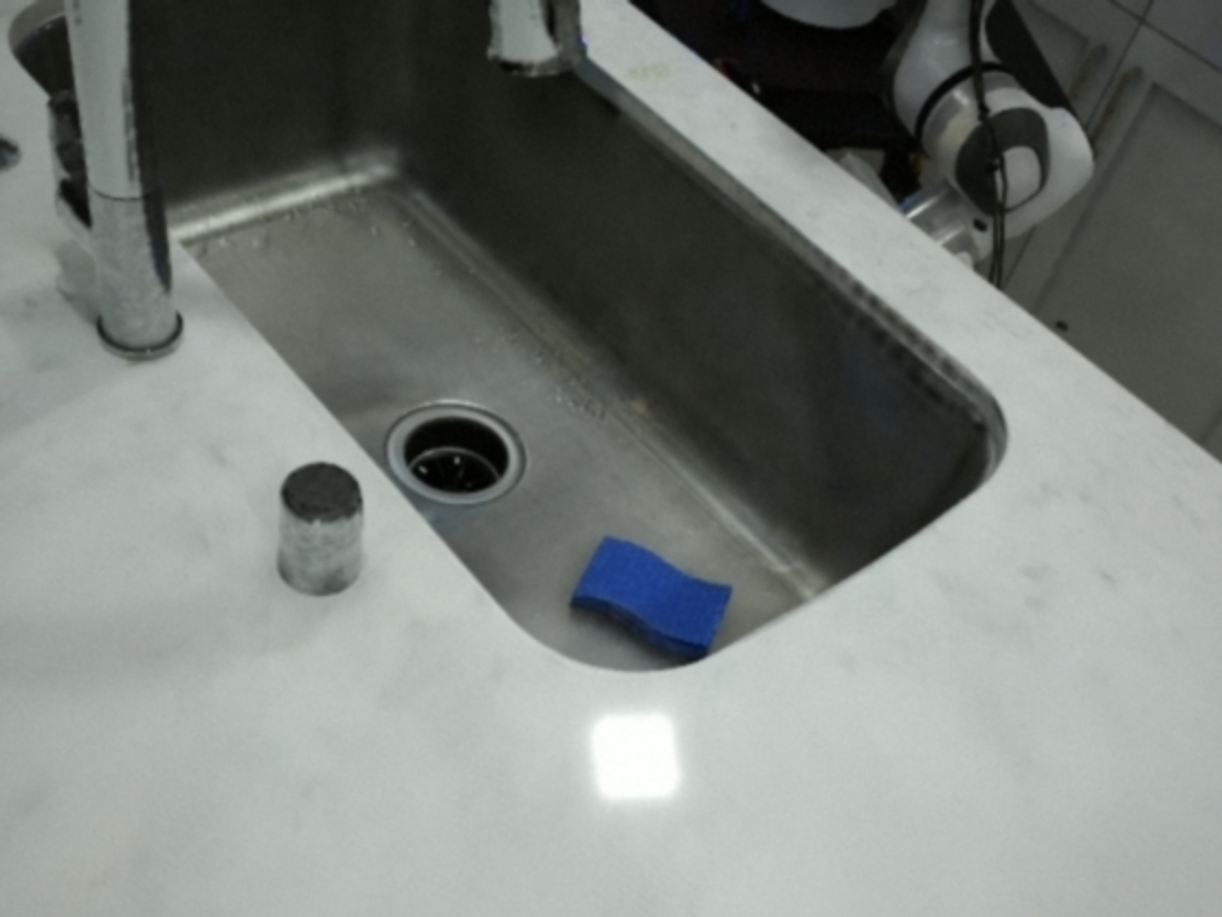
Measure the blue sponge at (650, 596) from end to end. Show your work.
Actual size ≈ 11.2 cm
Opposite edges: (586, 568), (718, 626)
Apparent size = √((718 - 586)² + (626 - 568)²) = 144 px
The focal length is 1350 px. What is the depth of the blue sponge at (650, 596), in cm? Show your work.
Distance from the camera = focal length · actual size / apparent size = 1350 · 11.2 / 144 = 105.0 cm
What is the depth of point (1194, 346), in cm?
208.9
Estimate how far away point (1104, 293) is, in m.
2.171
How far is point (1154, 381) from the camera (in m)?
2.166
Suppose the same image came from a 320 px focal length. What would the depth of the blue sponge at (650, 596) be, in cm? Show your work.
Distance from the camera = focal length · actual size / apparent size = 320 · 11.2 / 144 = 24.9 cm
